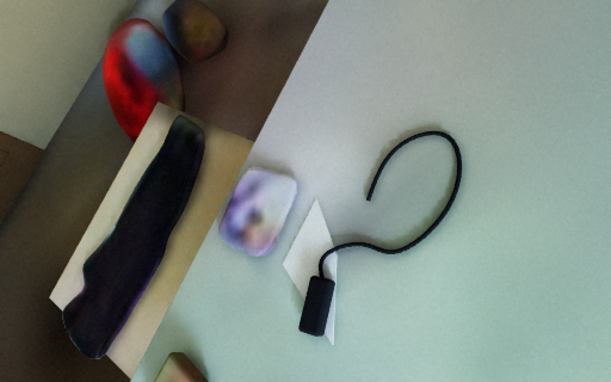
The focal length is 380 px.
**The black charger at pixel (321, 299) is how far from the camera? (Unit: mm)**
About 463 millimetres

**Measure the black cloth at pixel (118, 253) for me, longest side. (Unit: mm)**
About 591 millimetres

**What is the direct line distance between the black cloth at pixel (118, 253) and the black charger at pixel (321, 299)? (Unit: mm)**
About 660 millimetres

